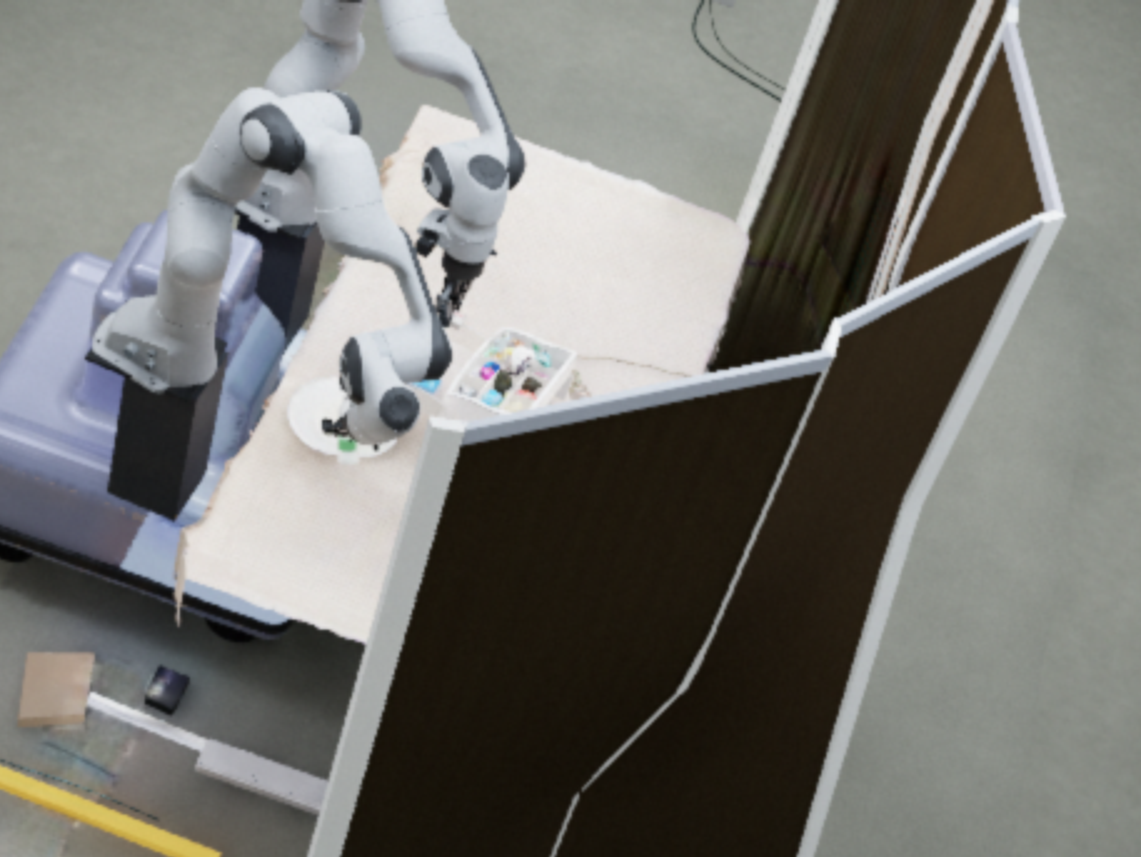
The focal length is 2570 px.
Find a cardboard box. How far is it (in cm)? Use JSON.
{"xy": [46, 703], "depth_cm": 491.3}
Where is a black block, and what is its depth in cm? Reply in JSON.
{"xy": [171, 693], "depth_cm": 500.0}
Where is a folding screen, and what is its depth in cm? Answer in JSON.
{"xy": [582, 585], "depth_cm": 364.2}
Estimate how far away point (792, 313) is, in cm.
552.2
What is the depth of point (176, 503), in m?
4.770
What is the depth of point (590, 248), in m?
5.073
